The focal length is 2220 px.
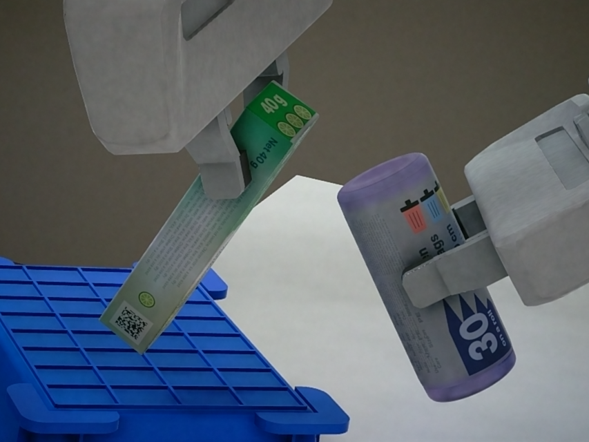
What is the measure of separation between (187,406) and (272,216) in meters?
0.606

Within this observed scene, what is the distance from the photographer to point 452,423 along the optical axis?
1.304m

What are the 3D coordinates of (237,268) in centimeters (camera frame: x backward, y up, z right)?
(-152.3, -3.3, -3.9)

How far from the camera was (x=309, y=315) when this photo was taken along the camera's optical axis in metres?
1.451

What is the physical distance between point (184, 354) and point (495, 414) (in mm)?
270

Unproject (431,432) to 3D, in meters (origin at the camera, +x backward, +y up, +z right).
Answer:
(-1.285, -0.122, 0.079)

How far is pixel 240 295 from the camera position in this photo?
57.81 inches

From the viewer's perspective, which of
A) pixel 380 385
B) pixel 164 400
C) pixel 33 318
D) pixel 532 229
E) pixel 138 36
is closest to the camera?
pixel 138 36

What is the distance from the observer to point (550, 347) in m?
1.467

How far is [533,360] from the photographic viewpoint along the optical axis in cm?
143.5

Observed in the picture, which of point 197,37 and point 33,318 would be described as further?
point 33,318

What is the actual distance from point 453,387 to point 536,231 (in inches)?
4.93

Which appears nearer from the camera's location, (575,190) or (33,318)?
(575,190)

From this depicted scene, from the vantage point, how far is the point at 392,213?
1.029m

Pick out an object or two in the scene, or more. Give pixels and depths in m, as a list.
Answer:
- long box (206,230): 1.000 m
- purple cylinder (407,210): 1.029 m

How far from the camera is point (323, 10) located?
3.417ft

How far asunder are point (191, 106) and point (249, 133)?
73 mm

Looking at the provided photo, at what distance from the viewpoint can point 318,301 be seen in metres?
1.483
